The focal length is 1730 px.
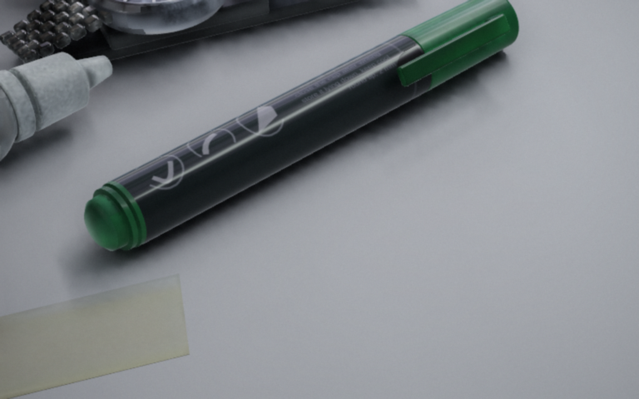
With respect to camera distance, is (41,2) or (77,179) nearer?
(77,179)

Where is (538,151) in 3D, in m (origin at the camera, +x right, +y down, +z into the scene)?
(0.052, -0.011, 0.412)

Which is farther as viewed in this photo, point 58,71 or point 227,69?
point 227,69

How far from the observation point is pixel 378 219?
39.3 centimetres

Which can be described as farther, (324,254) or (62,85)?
(62,85)

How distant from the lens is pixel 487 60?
448 millimetres

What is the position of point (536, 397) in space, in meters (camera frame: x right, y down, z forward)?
(0.043, 0.039, 0.341)

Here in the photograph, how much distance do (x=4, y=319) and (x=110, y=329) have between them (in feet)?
0.078

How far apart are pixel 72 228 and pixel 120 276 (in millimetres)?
23

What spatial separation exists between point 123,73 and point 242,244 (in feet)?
0.279

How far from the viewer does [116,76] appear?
0.453 m

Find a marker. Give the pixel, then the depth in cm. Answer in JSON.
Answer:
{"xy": [231, 145], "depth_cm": 39.5}

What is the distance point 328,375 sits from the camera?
13.81 inches

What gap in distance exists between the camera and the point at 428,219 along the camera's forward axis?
393 mm

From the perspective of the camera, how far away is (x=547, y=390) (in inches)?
13.51

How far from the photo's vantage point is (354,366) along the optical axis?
35.3 centimetres

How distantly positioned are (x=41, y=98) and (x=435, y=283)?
0.110m

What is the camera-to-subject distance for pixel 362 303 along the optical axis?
0.369 m
